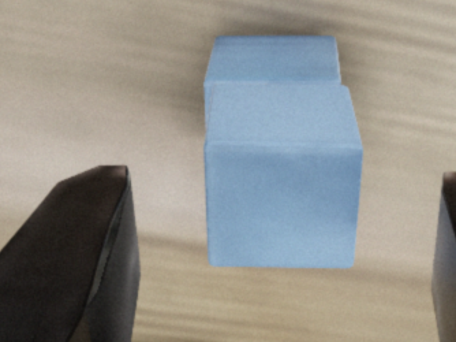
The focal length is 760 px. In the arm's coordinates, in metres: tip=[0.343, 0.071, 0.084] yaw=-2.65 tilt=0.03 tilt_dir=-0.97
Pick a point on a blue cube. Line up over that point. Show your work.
Blue cube: at (288, 208)
Where the gripper would land: (284, 187)
Offset right in the image ≈ 0.001 m
Offset up in the image ≈ -0.005 m
Image right, in the arm's axes = (cos(yaw), sin(yaw)) = (cos(-2.65), sin(-2.65)) = (-0.882, -0.472)
Image up, in the arm's axes = (-sin(yaw), cos(yaw)) = (0.472, -0.882)
Move = offset right · image right + offset up · image up = 0.001 · (-0.882, -0.472) + (-0.005) · (0.472, -0.882) = (-0.003, 0.004) m
Goal = tip + move = (0.343, 0.071) + (-0.003, 0.004) = (0.340, 0.075) m
Length of the move = √((-0.003)² + 0.004²) = 0.005 m
Lined up before the move (within 0.02 m)? 0.005 < 0.02, so yes
